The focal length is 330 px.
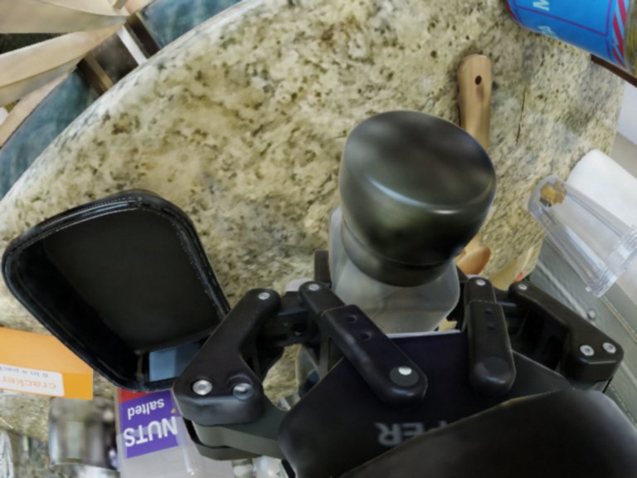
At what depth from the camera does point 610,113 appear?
13.44 inches

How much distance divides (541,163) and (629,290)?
229 mm

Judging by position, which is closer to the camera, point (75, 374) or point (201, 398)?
point (201, 398)

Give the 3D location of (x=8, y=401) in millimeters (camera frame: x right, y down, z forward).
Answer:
(-443, 232, 283)

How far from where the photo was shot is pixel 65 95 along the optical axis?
379 mm

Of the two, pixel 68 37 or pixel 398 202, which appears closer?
pixel 398 202

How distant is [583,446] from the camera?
1.05 inches

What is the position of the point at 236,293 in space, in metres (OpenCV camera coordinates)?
(-0.077, 0.051, 0.301)

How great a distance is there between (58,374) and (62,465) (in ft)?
0.678

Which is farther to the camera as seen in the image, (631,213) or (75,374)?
(631,213)

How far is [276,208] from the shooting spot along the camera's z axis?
0.834 feet

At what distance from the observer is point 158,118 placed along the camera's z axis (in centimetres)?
17.5

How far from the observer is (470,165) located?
0.299 feet

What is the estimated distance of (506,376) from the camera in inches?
2.66

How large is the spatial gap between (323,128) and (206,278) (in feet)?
0.430

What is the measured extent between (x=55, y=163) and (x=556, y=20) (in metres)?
0.354

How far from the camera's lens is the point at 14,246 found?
139 mm
